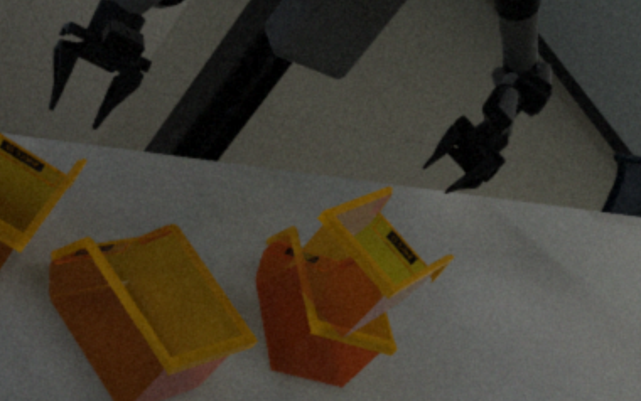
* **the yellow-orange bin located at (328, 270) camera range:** 4.3 ft
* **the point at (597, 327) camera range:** 7.0 ft
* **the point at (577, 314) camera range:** 7.0 ft
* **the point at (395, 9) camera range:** 5.6 ft
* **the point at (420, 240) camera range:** 6.3 ft
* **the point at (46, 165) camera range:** 4.4 ft
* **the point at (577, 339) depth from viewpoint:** 6.7 ft
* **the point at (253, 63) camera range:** 6.1 ft
